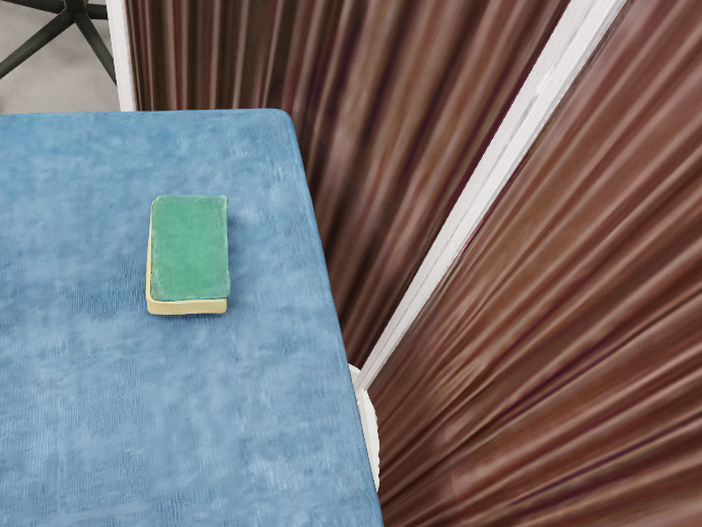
<question>For the log: distance between the spot at pixel column 71, row 194 and the office chair at column 72, row 14?</question>
<answer>Approx. 116.1 cm</answer>
<question>So how far away from us is the office chair at column 72, row 14 in this picture?</question>
<answer>Approx. 154.6 cm</answer>
<question>Please verify whether the lens is less than 40 cm from the spot at pixel column 318, row 429. (yes/no)</question>
<answer>No</answer>
<question>In this image, which is closer: the spot at pixel column 358, row 160 or the spot at pixel column 71, row 194?</question>
<answer>The spot at pixel column 71, row 194</answer>
<question>Hey, which is nearer the camera, the spot at pixel column 693, row 272 or the spot at pixel column 196, row 62?</question>
<answer>The spot at pixel column 693, row 272</answer>
<question>I want to know how far the spot at pixel column 182, row 312 is from the camera.</question>
<answer>Approx. 56.4 cm</answer>
<question>the depth at the spot at pixel column 340, row 213?</question>
<answer>Approx. 88.6 cm</answer>
<question>Please give distance of the spot at pixel column 182, row 312 from the spot at pixel column 693, row 272.</question>
<answer>Approx. 38.9 cm</answer>
